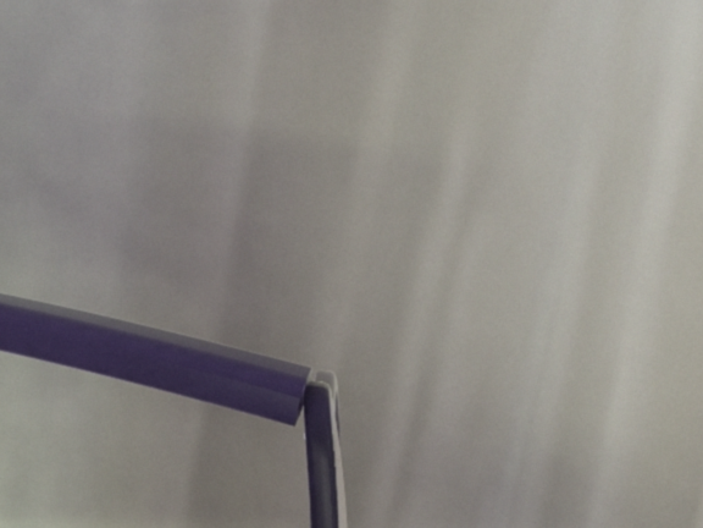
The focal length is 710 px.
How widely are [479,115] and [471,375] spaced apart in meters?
0.053

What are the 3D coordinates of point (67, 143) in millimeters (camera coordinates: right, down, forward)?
(-52, -22, 132)

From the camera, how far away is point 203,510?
0.149m

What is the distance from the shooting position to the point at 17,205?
13.4 cm

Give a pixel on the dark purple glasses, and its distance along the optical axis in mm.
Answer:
(0, 317), 68 mm

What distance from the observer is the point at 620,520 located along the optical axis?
0.521 ft

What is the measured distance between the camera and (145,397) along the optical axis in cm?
14.3

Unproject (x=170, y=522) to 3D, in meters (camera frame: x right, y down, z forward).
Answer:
(-0.038, 0.054, 0.149)

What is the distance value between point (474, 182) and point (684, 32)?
0.050m

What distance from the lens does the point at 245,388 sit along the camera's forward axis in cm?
6.6

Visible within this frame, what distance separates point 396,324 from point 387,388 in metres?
0.014

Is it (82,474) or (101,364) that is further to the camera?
(82,474)

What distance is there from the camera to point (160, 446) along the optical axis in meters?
0.145

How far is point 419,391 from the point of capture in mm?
148

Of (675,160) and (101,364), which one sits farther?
(675,160)

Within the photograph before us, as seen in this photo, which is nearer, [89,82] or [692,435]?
[89,82]

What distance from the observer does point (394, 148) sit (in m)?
0.138
